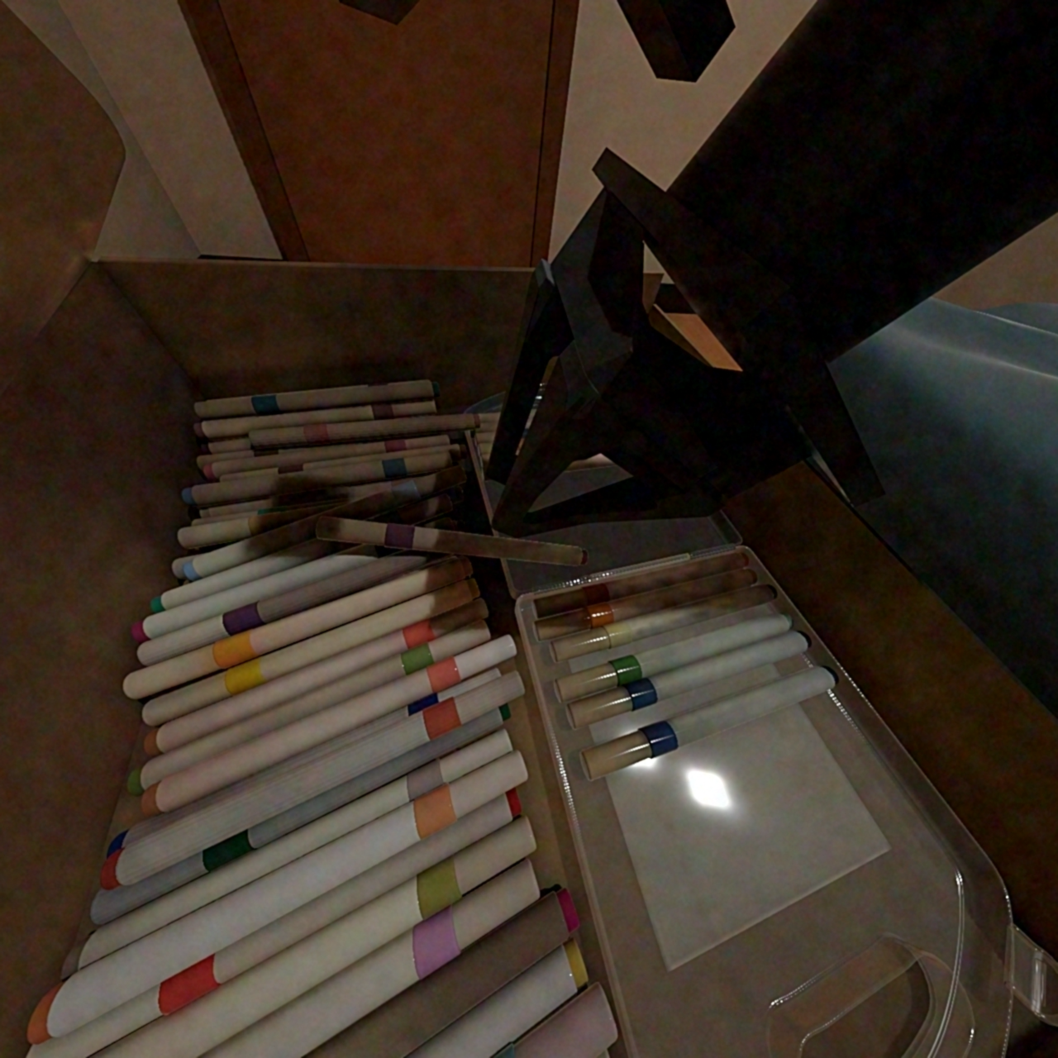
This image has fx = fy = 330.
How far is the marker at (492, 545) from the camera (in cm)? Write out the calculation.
Real size ~ 12.5 cm
Opposite edges: (316, 527), (588, 555)
Size in pixels = sqrt((588 - 316)**2 + (555 - 527)**2) = 273 px
Distance from the camera = focal length * real size / size in pixels = 330 * 12.5 / 273 = 15.1 cm
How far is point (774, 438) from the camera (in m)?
0.081
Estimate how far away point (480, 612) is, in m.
0.153
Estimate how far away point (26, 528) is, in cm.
10.1
